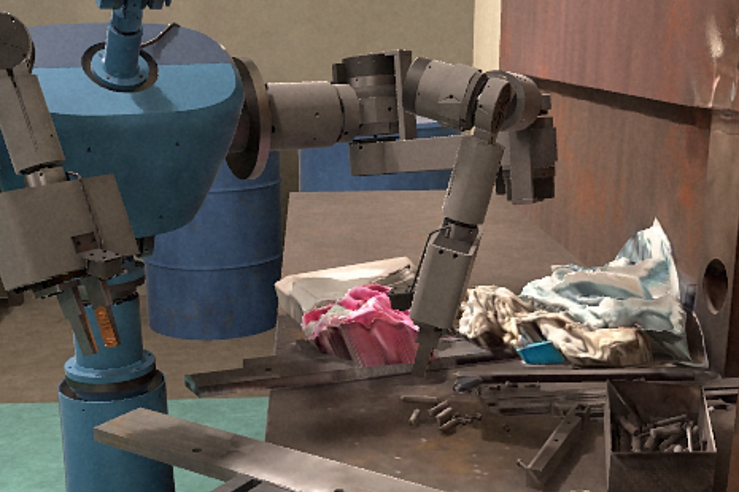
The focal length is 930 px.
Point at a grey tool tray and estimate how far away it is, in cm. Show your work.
Position in the image: (666, 484)
Edge pixels: (605, 437), (714, 445)
Apparent size = sqrt((714 - 605)^2 + (445 - 437)^2) = 109 px
Physical size ≈ 9.7 cm
Distance from the camera = focal length * physical size / apparent size = 930 * 9.7 / 109 = 82.8 cm
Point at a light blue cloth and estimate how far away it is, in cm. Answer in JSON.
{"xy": [647, 292], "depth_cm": 124.7}
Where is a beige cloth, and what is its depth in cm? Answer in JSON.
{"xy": [536, 322], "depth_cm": 120.6}
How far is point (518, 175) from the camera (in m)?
1.208
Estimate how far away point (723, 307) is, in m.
1.122
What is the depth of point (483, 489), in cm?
86.2
